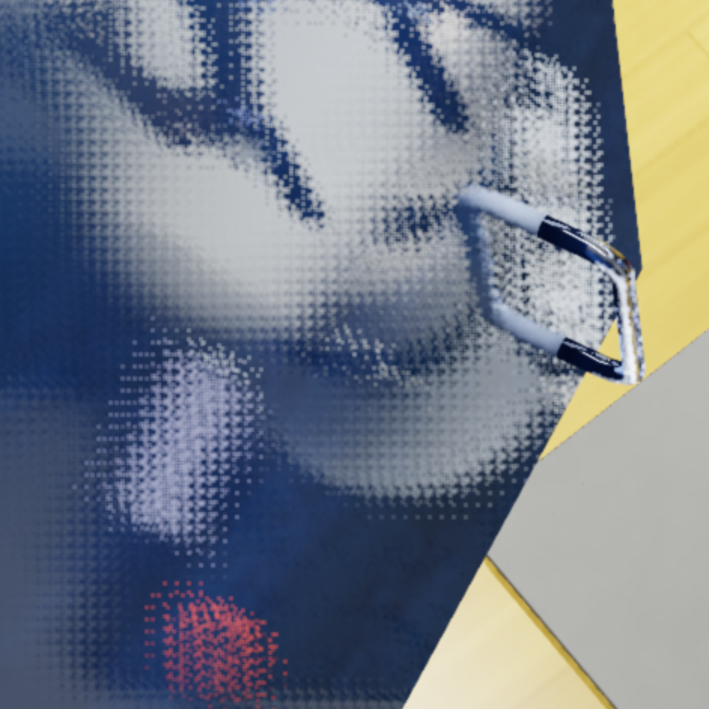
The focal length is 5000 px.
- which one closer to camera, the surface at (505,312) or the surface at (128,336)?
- Going with the surface at (128,336).
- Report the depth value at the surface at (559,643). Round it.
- I'd say 2.3m.
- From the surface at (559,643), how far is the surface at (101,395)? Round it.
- My estimate is 1.1m.
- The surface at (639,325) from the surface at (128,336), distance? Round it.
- Roughly 0.4m.
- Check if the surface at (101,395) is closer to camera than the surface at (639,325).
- yes
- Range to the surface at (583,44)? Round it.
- The surface at (583,44) sits about 1.4m away.
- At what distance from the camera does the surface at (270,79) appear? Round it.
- The surface at (270,79) sits about 1.2m away.
